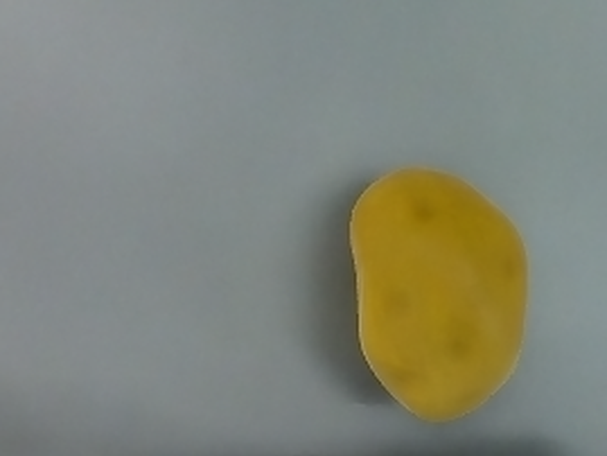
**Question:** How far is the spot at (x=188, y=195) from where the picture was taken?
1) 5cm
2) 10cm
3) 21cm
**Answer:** 3) 21cm

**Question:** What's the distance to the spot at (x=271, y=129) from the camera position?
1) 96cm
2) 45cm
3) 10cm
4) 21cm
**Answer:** 4) 21cm

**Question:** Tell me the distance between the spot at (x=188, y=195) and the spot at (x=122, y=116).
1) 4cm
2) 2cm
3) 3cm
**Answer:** 1) 4cm

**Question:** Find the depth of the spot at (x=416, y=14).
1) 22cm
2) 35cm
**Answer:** 1) 22cm

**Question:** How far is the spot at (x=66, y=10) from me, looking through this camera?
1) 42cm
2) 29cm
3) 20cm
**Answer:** 3) 20cm

